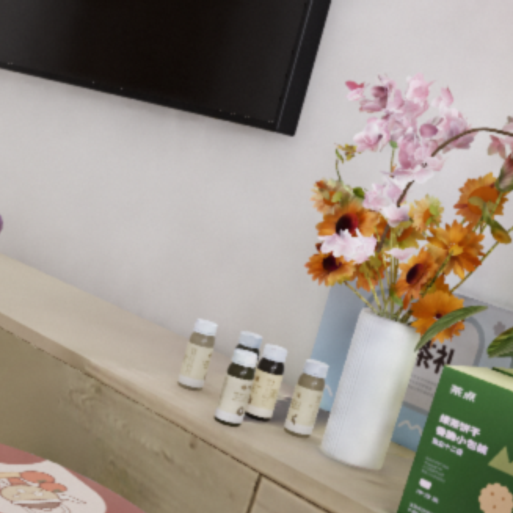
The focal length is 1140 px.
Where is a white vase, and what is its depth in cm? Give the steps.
Location: (372, 344)
Edge pixels: (340, 379), (402, 398)
Size in the image = sqrt((402 - 340)^2 + (398 - 379)^2) = 65 px
True size: about 8.7 cm
Depth = focal length * true size / size in the image = 1140 * 8.7 / 65 = 152.6 cm
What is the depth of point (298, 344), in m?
1.910
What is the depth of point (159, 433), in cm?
161.0
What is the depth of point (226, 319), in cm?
204.2
